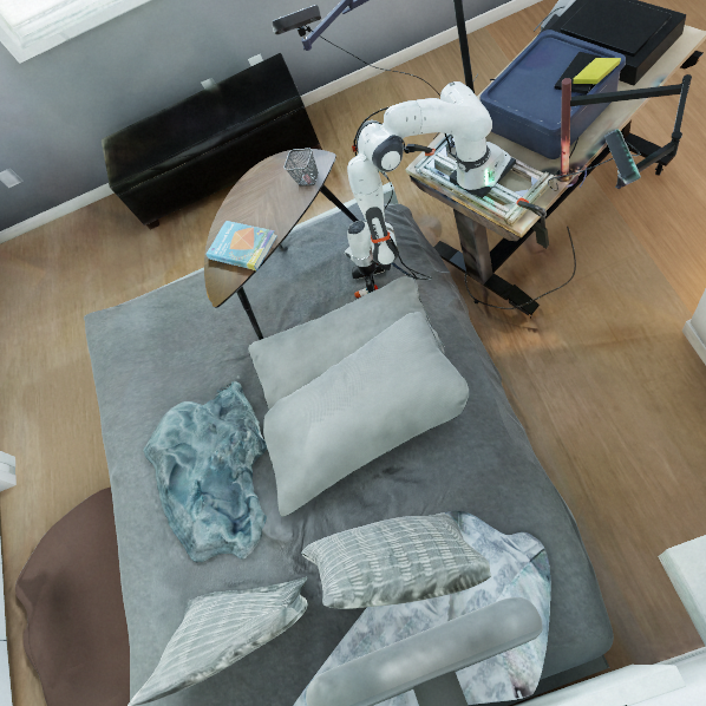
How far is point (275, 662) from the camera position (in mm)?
2106

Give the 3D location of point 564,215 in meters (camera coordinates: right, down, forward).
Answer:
(1.090, -0.707, 3.183)

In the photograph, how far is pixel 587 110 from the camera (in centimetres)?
234.0

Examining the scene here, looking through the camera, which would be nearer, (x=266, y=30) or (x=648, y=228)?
(x=648, y=228)

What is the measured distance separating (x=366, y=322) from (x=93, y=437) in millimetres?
1827

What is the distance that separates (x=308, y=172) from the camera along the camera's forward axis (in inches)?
90.17

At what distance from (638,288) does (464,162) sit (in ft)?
3.90

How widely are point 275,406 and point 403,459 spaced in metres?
0.52

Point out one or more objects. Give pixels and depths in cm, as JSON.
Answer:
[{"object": "patterned pillow", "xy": [242, 625], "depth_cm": 194.9}, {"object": "book", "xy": [236, 252], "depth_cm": 228.5}, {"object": "mesh box", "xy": [313, 172], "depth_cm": 233.0}, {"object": "wooden side table", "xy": [279, 204], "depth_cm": 237.1}, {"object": "grey pillow", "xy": [391, 412], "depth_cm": 214.5}, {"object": "teal blanket", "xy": [190, 478], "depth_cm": 244.4}]

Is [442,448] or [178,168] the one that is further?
[178,168]

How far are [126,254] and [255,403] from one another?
185.5 cm

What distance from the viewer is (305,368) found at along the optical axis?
2.38 meters

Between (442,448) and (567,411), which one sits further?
(567,411)

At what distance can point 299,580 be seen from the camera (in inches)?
86.34

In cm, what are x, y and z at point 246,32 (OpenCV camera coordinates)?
(-61.2, -183.5, 352.2)

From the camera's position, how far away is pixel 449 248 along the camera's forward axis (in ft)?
10.15

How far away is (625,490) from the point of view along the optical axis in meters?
2.54

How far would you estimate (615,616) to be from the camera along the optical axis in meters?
2.36
